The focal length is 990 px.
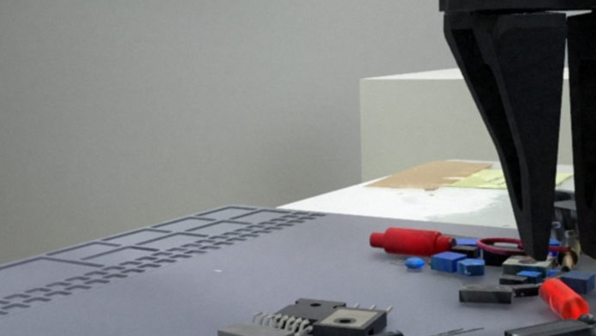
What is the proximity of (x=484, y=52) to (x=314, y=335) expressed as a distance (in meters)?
0.093

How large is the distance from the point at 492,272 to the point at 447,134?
137.0 centimetres

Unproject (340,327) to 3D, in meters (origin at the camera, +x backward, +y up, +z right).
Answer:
(-0.281, -0.045, 0.012)

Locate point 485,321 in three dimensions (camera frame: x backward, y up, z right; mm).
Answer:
(-301, -47, 57)

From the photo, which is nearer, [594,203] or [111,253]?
[594,203]

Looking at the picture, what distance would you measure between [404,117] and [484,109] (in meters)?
1.455

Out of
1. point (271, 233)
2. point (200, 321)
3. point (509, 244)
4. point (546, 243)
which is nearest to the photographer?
point (546, 243)

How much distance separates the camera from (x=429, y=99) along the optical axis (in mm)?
1726

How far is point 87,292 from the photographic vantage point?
1.156 feet

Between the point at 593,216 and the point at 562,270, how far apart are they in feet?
0.173

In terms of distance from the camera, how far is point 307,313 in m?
0.296

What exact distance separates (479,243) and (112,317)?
0.459ft

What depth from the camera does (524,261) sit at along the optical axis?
351 mm

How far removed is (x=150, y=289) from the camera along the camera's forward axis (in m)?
0.354

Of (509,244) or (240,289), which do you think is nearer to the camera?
(240,289)

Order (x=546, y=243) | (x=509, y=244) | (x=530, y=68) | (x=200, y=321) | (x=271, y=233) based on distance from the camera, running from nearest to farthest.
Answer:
(x=530, y=68) → (x=546, y=243) → (x=200, y=321) → (x=509, y=244) → (x=271, y=233)

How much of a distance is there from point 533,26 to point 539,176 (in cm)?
4.5

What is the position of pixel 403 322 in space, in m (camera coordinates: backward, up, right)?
(-0.303, -0.047, 0.032)

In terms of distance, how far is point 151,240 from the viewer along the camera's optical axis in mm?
443

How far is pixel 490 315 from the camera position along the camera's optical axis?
12.10 inches

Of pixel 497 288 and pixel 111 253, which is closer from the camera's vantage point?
pixel 497 288

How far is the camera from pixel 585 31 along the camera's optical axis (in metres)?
0.306

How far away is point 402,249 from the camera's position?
0.386 meters
